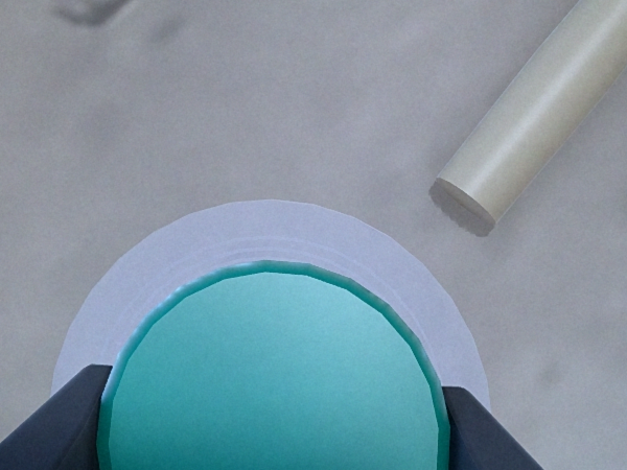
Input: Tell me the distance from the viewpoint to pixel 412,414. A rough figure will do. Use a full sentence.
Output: Seen from the camera, pixel 412,414 lies at a depth of 10 centimetres.
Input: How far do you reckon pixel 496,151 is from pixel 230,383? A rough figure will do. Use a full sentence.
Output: Measured point to point, pixel 496,151 and pixel 230,383 are 23 centimetres apart.
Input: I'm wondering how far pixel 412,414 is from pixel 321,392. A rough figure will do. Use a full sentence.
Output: From pixel 321,392 to pixel 412,414 it is 1 centimetre.
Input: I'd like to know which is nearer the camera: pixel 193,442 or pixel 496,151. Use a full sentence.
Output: Of the two, pixel 193,442 and pixel 496,151, the one nearest the camera is pixel 193,442.
